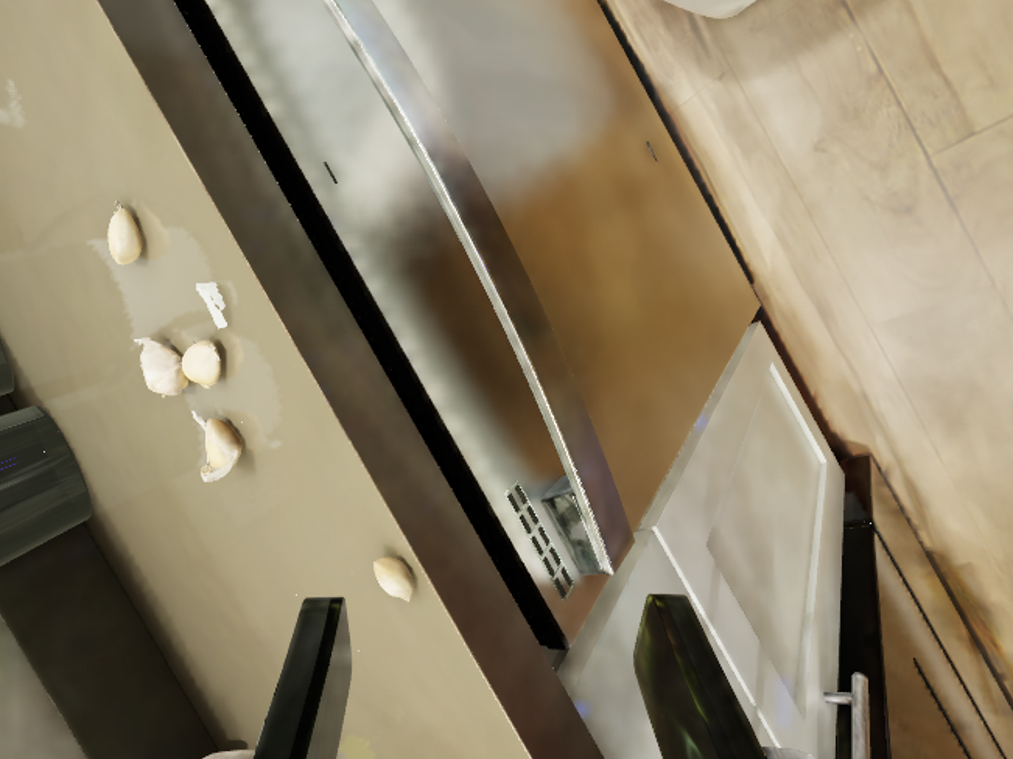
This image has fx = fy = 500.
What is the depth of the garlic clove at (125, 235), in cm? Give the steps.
Physical size ~ 2.9 cm
Edge pixels: (125, 209), (125, 264)
Size in pixels = 264 - 209 = 55 px
Depth = focal length * physical size / size in pixels = 500 * 2.9 / 55 = 26.4 cm
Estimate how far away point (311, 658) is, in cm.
8.2
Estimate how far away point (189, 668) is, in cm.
58.7
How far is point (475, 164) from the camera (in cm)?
40.0
